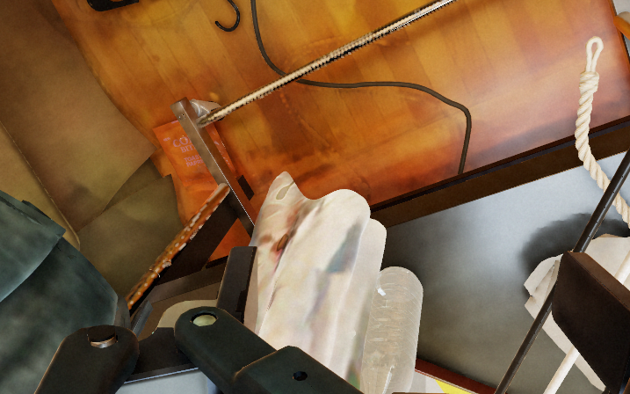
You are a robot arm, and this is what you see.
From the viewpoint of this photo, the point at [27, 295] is 16.6 in away.
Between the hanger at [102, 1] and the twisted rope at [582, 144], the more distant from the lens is the hanger.
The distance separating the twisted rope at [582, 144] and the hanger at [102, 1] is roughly 35.6 in.
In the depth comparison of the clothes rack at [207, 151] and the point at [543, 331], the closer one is the point at [543, 331].
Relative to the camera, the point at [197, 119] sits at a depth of 39.9 in.
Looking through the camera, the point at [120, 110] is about 45.6 in away.
